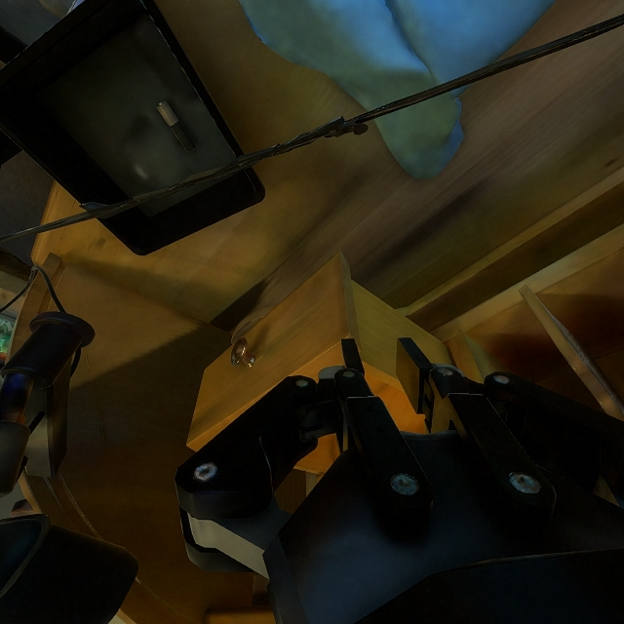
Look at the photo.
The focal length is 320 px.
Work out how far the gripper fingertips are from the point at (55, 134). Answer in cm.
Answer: 35.9 cm
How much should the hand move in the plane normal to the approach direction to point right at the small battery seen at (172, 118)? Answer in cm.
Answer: left by 16.2 cm; up by 15.5 cm
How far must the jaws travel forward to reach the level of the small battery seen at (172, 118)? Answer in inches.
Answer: 7.1 in
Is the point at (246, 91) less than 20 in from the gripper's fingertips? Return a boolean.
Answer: true
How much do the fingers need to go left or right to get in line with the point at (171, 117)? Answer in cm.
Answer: left by 16.3 cm
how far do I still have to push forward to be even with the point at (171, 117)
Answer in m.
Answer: 0.181 m
